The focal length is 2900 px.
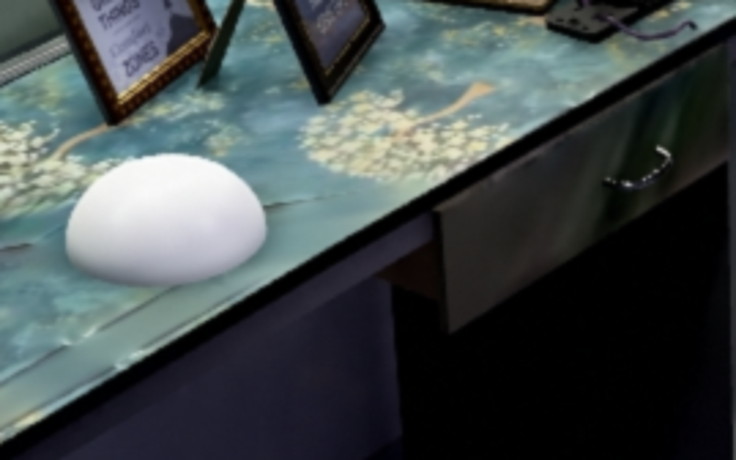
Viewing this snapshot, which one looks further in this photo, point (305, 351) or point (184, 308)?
point (305, 351)

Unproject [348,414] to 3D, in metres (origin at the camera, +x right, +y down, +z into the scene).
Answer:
(-0.025, 0.244, 3.836)

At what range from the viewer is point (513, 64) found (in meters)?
3.04

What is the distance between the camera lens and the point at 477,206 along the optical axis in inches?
112.54

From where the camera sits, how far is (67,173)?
2892 mm

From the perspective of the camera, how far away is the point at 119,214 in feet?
8.81

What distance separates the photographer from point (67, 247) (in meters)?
2.74

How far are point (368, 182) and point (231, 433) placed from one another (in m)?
0.91

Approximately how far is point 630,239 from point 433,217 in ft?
1.98

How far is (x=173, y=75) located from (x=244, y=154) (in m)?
0.19

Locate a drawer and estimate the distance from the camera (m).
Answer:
(463, 253), 2.863 m

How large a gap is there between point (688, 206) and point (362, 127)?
521mm

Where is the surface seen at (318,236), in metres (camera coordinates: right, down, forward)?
(-0.046, 0.006, 2.737)

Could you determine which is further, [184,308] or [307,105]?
[307,105]

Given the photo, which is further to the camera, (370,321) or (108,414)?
(370,321)

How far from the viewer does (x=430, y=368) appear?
3732mm

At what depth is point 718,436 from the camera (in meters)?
3.41

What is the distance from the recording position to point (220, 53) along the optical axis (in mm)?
3048
